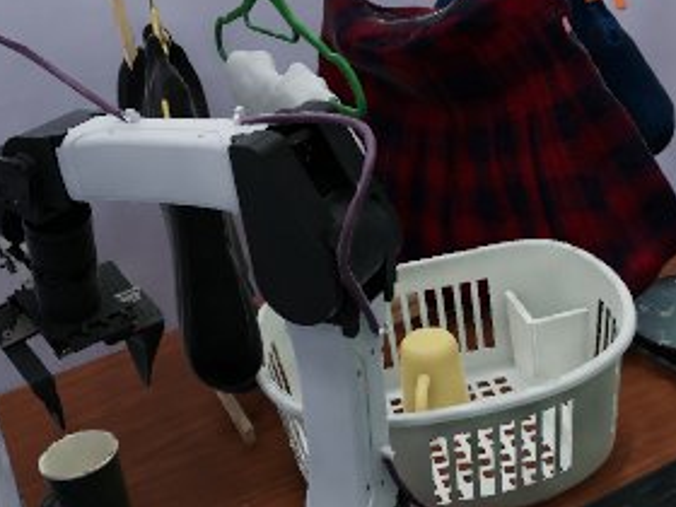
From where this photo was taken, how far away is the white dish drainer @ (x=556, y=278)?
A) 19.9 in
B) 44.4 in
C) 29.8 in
B
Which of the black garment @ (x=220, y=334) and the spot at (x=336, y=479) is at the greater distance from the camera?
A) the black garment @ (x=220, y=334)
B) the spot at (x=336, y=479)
A
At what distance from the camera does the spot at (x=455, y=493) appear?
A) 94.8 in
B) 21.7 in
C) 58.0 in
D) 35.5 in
D
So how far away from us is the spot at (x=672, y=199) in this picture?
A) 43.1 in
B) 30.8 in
A
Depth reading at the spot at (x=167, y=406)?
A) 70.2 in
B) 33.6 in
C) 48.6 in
C
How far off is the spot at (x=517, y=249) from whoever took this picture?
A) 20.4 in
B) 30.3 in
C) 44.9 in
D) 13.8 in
C
